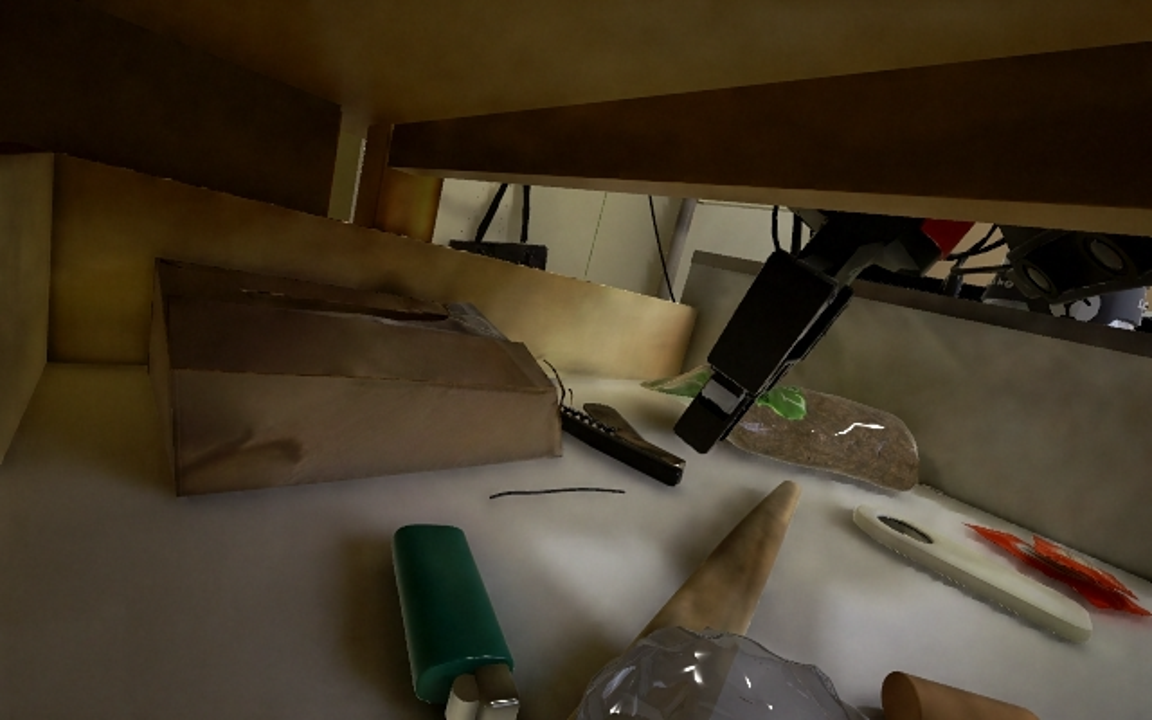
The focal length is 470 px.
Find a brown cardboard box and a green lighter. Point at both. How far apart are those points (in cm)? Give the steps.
Brown cardboard box: pixel (236, 359), depth ≈ 14.8 cm
Green lighter: pixel (449, 621), depth ≈ 11.9 cm
Gap in the image plane ≈ 9.9 cm
Depth gap = 14.8 - 11.9 = 2.9 cm
Total distance = sqrt(gap in the image plane^2 + depth gap^2) = sqrt(9.9^2 + 2.9^2) = 10.3 cm
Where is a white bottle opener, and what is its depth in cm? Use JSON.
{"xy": [1055, 605], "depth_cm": 22.4}
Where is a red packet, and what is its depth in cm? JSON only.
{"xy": [1091, 589], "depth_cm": 26.2}
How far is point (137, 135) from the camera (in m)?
0.248
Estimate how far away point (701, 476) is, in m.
0.297
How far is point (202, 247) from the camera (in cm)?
25.2
